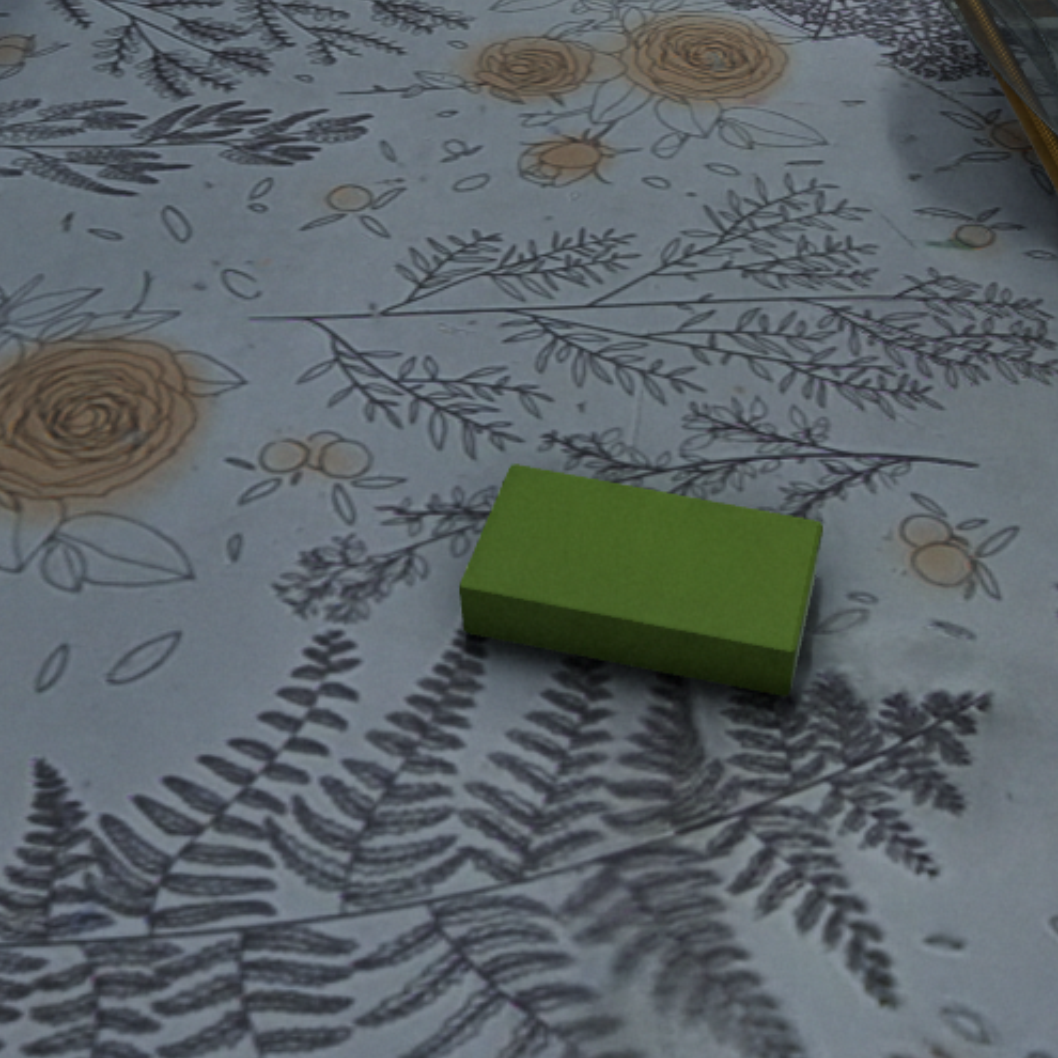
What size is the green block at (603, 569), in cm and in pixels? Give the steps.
Real size ~ 5.3 cm
Edges: (477, 545), (807, 609)
Apparent size = sqrt((807 - 477)**2 + (609 - 545)**2) = 336 px
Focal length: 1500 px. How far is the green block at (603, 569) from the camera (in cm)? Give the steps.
Depth = focal length * real size / apparent size = 1500 * 5.3 / 336 = 23.7 cm
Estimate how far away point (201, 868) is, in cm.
20.8
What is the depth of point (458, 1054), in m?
0.192
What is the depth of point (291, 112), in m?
0.337
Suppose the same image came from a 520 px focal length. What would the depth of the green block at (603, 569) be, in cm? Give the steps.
Depth = focal length * real size / apparent size = 520 * 5.3 / 336 = 8.2 cm
